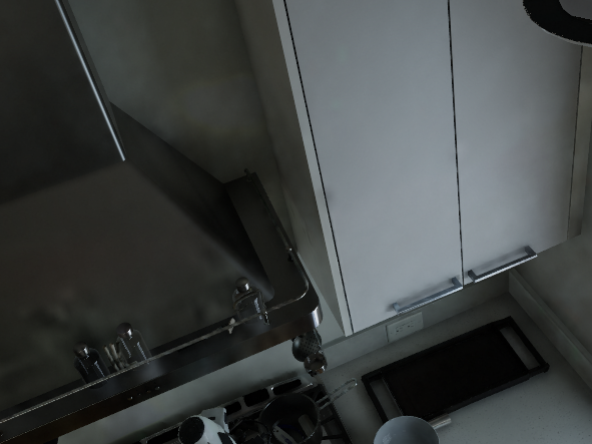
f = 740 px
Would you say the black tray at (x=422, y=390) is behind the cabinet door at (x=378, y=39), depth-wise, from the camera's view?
yep
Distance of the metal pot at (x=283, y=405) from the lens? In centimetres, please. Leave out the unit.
215
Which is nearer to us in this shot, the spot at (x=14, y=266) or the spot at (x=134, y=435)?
spot at (x=14, y=266)
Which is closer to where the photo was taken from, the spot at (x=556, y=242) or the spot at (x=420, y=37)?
spot at (x=420, y=37)
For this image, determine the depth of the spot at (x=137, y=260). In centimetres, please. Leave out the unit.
144
